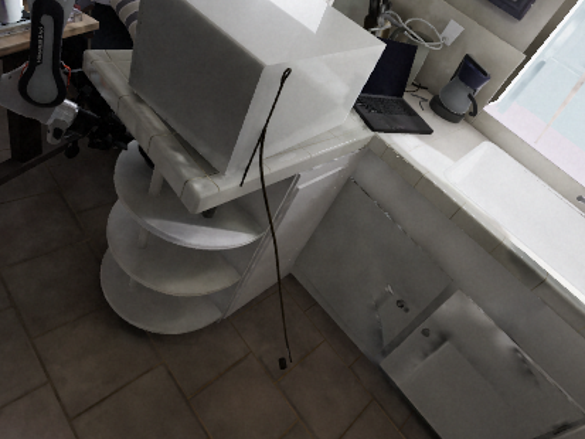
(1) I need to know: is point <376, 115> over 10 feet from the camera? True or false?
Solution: false
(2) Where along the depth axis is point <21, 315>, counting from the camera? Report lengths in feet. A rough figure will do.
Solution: 5
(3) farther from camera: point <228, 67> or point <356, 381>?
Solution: point <356, 381>
